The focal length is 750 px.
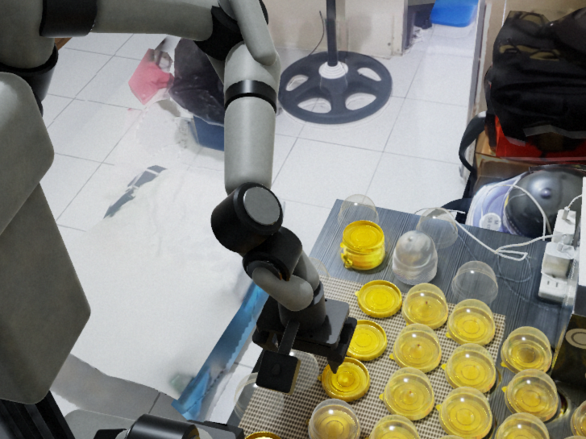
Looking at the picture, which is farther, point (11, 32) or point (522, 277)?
point (522, 277)

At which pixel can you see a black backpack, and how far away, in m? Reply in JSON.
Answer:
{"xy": [565, 73], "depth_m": 1.492}

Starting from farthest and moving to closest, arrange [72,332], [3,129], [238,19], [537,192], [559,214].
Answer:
1. [537,192]
2. [559,214]
3. [72,332]
4. [238,19]
5. [3,129]

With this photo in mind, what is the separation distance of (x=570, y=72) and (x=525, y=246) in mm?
461

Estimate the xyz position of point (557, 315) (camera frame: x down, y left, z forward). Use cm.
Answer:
(14.2, -39.2, 112.0)

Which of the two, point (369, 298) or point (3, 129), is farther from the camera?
point (369, 298)

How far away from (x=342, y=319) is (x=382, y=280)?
0.903 ft

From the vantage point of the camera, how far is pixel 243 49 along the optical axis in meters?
0.916

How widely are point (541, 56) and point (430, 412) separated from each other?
844 mm

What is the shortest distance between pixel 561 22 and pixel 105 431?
1256 mm

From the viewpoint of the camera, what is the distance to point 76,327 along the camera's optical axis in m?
1.032

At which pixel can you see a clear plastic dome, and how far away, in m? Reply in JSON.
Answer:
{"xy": [339, 428], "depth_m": 0.966}

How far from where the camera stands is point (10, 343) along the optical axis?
0.890 m

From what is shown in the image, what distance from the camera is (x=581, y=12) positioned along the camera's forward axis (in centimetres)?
157.0

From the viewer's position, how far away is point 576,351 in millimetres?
980

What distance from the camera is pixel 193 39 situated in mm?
936

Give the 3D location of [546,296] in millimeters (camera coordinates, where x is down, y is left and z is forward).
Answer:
(115, -382, 1135)

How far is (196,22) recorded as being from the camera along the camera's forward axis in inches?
35.76

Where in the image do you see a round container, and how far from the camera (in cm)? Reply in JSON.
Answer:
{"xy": [471, 358], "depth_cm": 101.7}

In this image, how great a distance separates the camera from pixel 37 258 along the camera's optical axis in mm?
917
